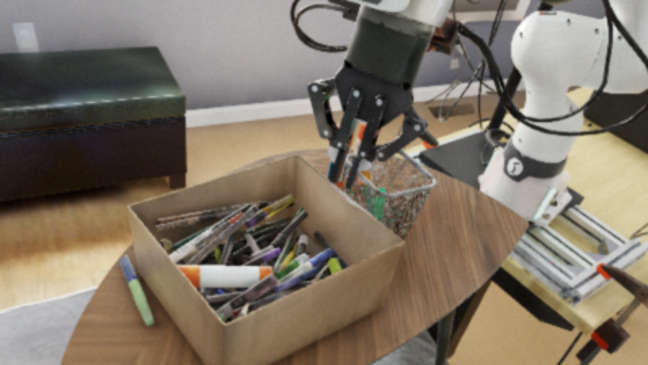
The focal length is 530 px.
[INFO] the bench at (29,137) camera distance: 73.1 inches
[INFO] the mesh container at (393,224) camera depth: 28.0 inches
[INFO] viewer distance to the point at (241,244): 25.8 inches
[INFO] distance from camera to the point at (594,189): 53.6 inches
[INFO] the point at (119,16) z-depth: 87.8 inches
